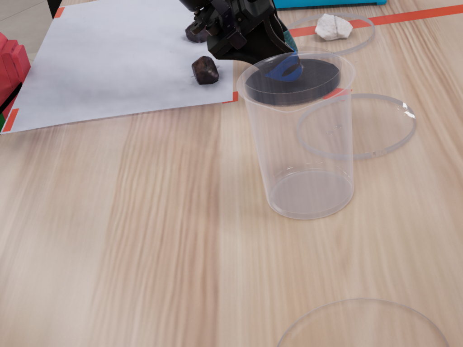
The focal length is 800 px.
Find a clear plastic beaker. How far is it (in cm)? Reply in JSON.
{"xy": [315, 153], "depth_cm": 51.2}
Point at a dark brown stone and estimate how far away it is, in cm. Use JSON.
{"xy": [209, 69], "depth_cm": 72.5}
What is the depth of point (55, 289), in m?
0.526
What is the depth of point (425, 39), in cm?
74.3
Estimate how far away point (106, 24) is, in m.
0.896
